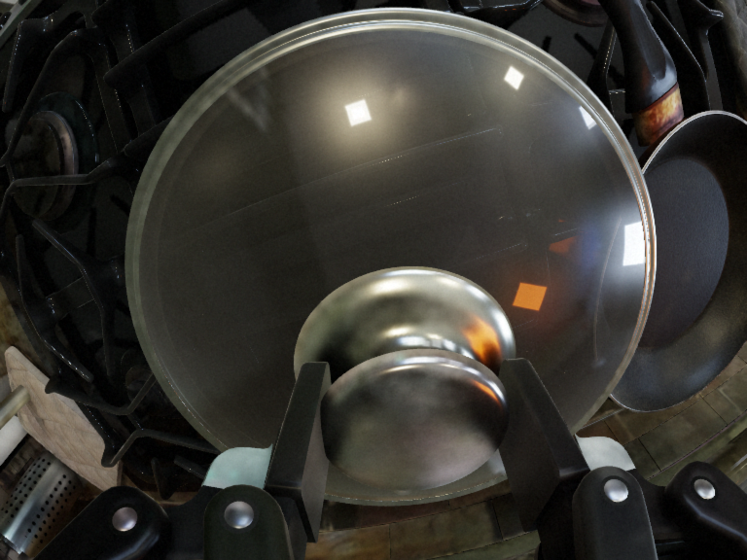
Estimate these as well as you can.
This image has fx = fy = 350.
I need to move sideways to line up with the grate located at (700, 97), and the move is 217 mm right.
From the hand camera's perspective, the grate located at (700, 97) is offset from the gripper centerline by 119 mm up.
